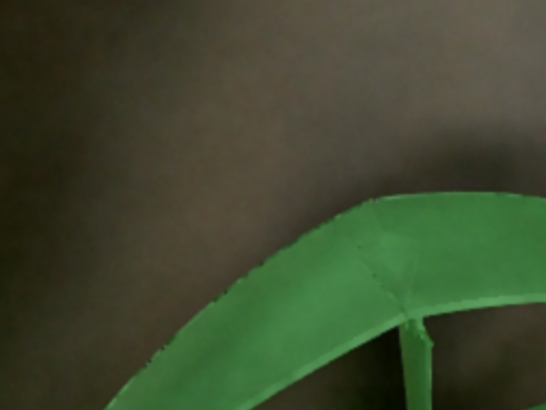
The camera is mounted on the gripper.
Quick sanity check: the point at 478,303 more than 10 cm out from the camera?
No.
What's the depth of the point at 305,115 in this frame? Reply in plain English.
12.0 cm or so.
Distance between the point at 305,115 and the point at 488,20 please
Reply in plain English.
About 2.4 cm.
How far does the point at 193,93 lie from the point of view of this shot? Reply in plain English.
12.4 cm or so.
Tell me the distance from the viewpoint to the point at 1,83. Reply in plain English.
I'd estimate 13.2 cm.
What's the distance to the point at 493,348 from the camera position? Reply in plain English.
The camera is 12.0 cm from the point at 493,348.
